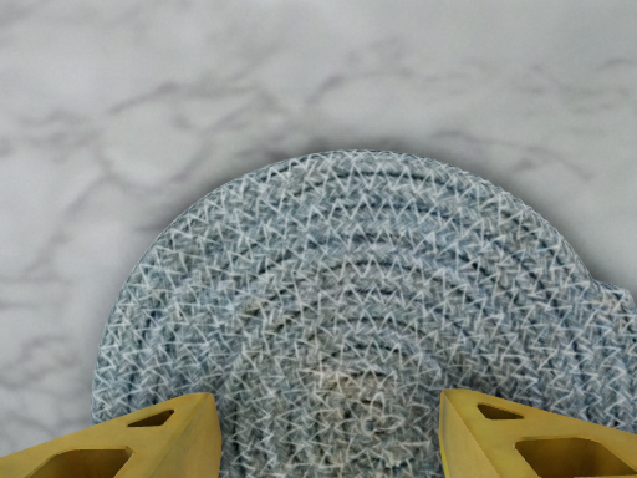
Does the point at (612, 472) fall at a range of less than 3 cm from the camera? Write 1 for yes and 0 for no.
0

Need depth of the point at (594, 321) from the camera. Give it in centimetres. Round it.
9 cm

I want to know how far the point at (381, 203) is from the camera. Give it in centimetres. Round it.
9 cm

please estimate depth for the point at (342, 19)
Give it in centimetres. Round it.
10 cm

Estimate how far the point at (612, 472) lies from the point at (594, 321) in the physical scene. Give it in centimetres. Round it.
4 cm

